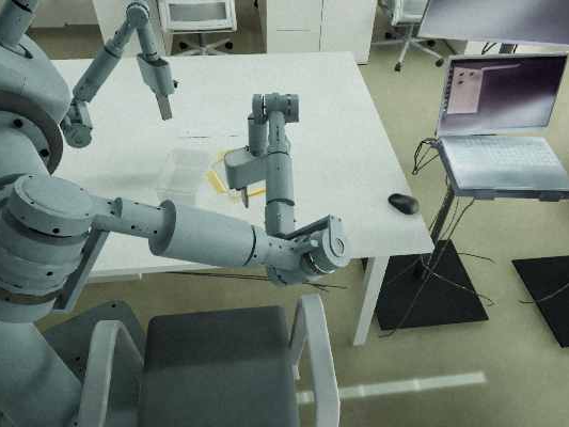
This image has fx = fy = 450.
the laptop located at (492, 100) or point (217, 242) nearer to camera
Point (217, 242).
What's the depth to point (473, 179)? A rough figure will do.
Roughly 1.2 m.
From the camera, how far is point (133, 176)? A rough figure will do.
Roughly 1.4 m.
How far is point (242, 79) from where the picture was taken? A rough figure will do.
Roughly 1.9 m.
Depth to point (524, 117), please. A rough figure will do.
Roughly 1.3 m.
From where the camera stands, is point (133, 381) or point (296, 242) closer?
Point (296, 242).
